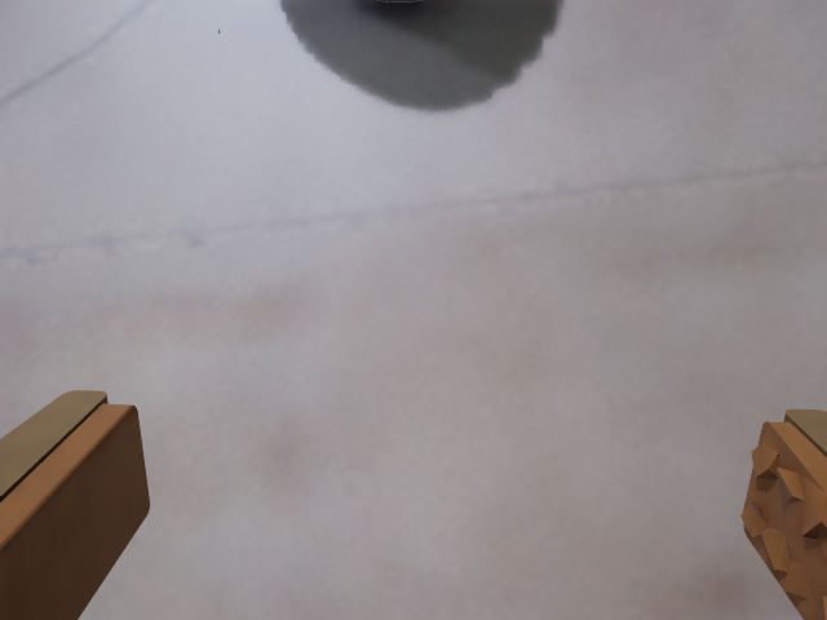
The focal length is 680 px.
Input: What depth would a depth sensor at the camera report for the spot at (160, 106) (millimetres)? Leave out the unit.
Output: 170
Input: Would the gripper still be short of the spot at (352, 459) after advancing 42 millimetres in the direction it points?
Output: yes
Input: how much to move the arm left or right and up or down so it lines up with the spot at (164, 598)
Report lengths in millimetres. Leave out the unit. Use signs: + is left and up.
Output: [61, -75]
Input: For the fingers to point straight at the spot at (160, 106), how much horizontal and vertical travel is needed (millimetres)? Leave out the unit. Count left and up as positive.
Output: [70, 30]
Input: Compute the lateral displacement of the spot at (352, 459) from the center of the fingertips. Report lengths in millimetres. Leave out the unit. Positive means left.
Output: 19
